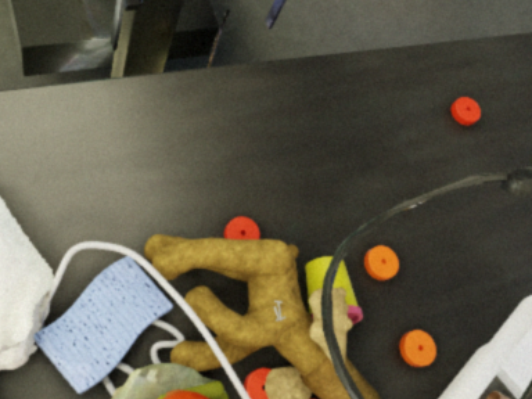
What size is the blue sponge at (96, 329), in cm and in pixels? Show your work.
Physical size ≈ 10.6 cm
Endpoints: (56, 368), (150, 280)
Size in the image = √((150 − 56)² + (368 − 280)²) = 129 px
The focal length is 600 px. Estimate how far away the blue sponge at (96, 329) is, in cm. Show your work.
Distance = focal length × physical size / size in the image = 600 × 10.6 / 129 = 49.3 cm
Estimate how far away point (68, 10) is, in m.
1.240
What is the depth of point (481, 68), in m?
0.768
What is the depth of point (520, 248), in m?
0.671
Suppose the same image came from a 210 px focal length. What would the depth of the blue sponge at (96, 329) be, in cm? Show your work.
Distance = focal length × physical size / size in the image = 210 × 10.6 / 129 = 17.3 cm
